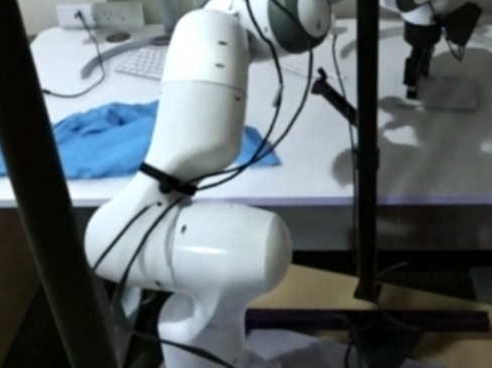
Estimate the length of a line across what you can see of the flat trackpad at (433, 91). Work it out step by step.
Real span: about 16.1 cm
Opposite edges: (396, 90), (475, 93)
Span in pixels = sqrt((475 - 396)^2 + (93 - 90)^2) = 79 px
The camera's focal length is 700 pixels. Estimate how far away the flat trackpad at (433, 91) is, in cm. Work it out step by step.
Distance = focal length * real span / span in pixels = 700 * 16.1 / 79 = 142.7 cm
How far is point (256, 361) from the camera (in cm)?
97.5
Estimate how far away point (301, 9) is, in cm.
88.3
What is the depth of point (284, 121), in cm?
140.6
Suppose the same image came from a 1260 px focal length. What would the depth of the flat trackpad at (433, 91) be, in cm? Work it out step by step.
Distance = focal length * real span / span in pixels = 1260 * 16.1 / 79 = 256.8 cm
